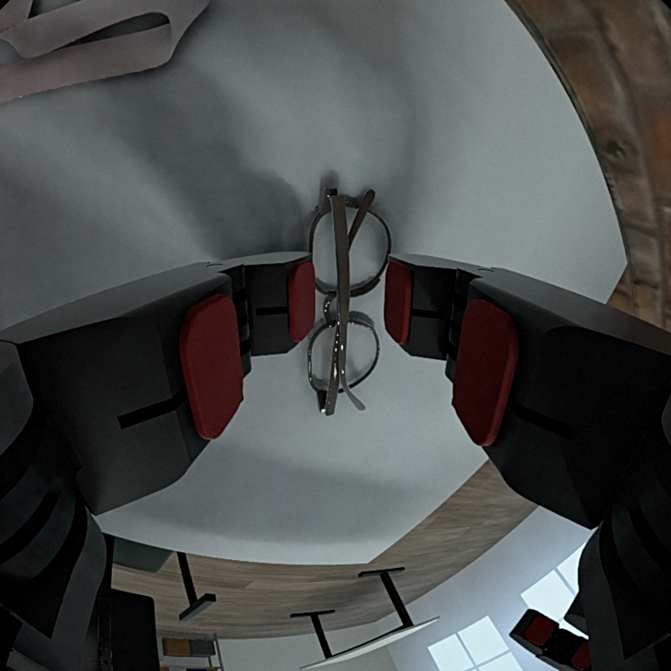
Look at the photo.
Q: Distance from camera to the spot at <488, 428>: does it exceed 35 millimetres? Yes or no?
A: yes
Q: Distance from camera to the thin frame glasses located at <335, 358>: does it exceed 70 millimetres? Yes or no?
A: yes
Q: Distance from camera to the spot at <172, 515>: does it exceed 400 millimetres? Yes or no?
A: no
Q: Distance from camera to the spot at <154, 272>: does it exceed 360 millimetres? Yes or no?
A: no
